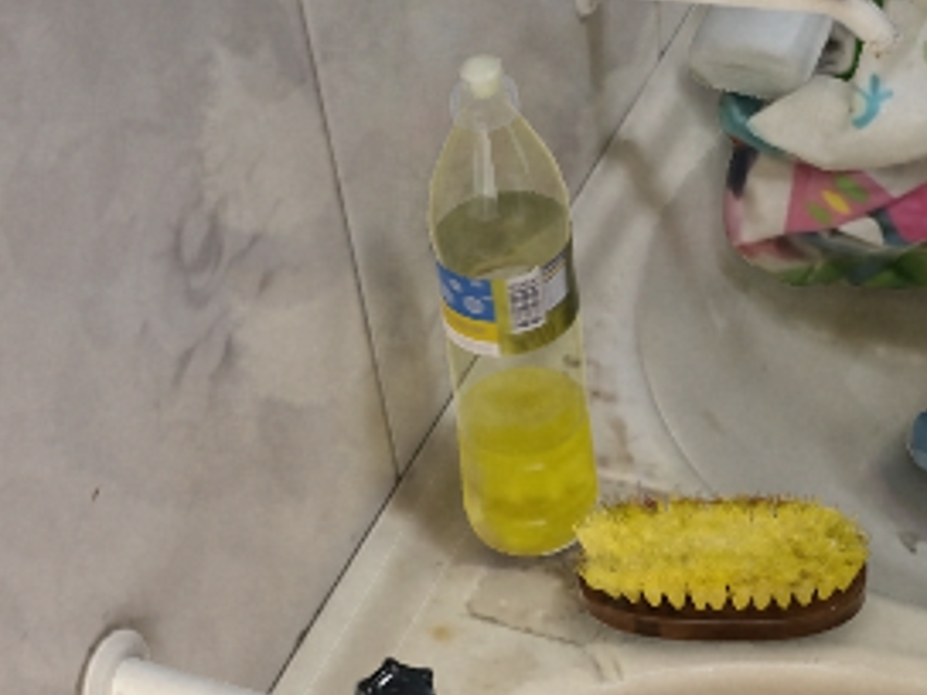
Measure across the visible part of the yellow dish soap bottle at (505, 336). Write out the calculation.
True size ≈ 5.7 cm
Endpoints: (447, 344), (582, 327)
Apparent size = √((582 − 447)² + (344 − 327)²) = 136 px
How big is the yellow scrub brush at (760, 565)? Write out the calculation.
True size ≈ 12.2 cm
Endpoints: (575, 565), (865, 565)
Apparent size = 865 − 575 = 290 px
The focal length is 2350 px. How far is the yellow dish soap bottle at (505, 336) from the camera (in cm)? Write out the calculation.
Distance from the camera = focal length × true size / apparent size = 2350 × 5.7 / 136 = 98.5 cm
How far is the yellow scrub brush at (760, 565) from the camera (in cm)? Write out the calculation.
Distance from the camera = focal length × true size / apparent size = 2350 × 12.2 / 290 = 98.9 cm
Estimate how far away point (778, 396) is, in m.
1.279
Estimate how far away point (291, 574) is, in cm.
99.8
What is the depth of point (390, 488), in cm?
106.8
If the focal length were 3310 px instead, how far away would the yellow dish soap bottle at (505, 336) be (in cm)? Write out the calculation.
Distance from the camera = focal length × true size / apparent size = 3310 × 5.7 / 136 = 138.7 cm
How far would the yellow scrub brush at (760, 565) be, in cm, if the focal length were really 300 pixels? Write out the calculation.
Distance from the camera = focal length × true size / apparent size = 300 × 12.2 / 290 = 12.6 cm
